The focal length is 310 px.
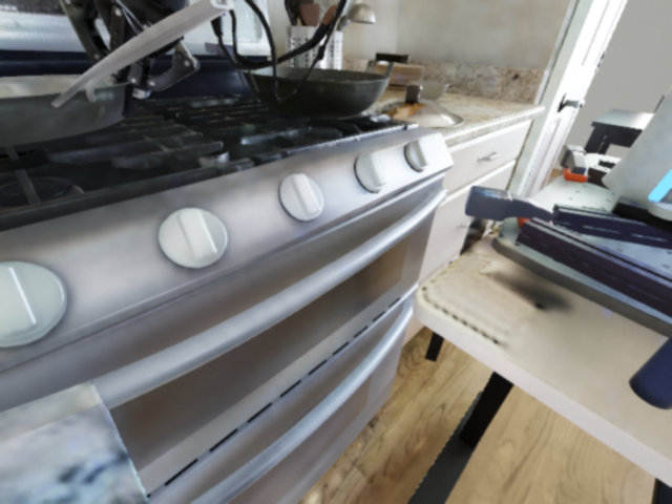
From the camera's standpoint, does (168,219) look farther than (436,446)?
No

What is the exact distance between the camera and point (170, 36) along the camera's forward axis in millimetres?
216

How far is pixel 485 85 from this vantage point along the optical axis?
1.165 meters

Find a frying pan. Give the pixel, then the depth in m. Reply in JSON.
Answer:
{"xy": [70, 101], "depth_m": 0.297}

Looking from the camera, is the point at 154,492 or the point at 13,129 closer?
the point at 13,129

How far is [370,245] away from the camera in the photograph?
1.320 feet

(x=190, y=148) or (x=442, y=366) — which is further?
(x=442, y=366)

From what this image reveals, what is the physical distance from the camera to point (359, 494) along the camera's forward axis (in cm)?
89.1

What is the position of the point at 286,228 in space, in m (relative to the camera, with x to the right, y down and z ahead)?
(-0.056, -0.026, 0.345)

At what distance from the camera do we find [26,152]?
0.482m

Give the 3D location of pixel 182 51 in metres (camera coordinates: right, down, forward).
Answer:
(-0.169, -0.220, 0.339)

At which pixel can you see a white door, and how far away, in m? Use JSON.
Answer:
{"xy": [606, 23], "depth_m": 1.200}

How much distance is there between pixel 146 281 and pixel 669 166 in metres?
0.534

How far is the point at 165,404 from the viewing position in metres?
0.339

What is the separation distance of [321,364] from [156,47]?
0.508 m

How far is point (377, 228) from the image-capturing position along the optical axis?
497 millimetres

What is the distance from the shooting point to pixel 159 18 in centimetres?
32.0

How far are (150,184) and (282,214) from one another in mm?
140

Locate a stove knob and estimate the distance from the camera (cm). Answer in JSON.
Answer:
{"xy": [195, 228], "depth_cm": 27.4}

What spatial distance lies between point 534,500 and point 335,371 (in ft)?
2.651
